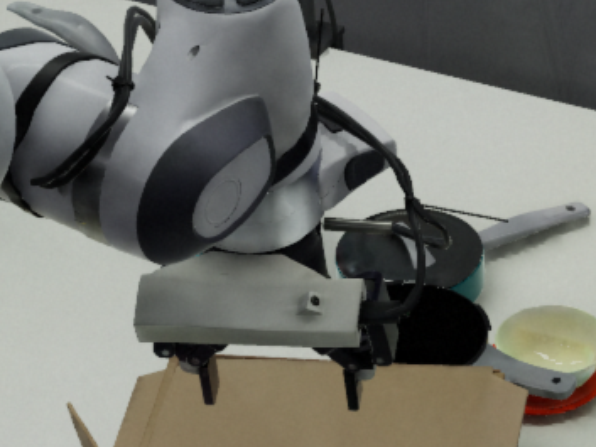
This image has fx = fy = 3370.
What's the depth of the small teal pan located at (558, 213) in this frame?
approx. 2.61m
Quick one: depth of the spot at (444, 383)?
approx. 2.29m
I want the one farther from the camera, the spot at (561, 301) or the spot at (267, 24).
the spot at (561, 301)
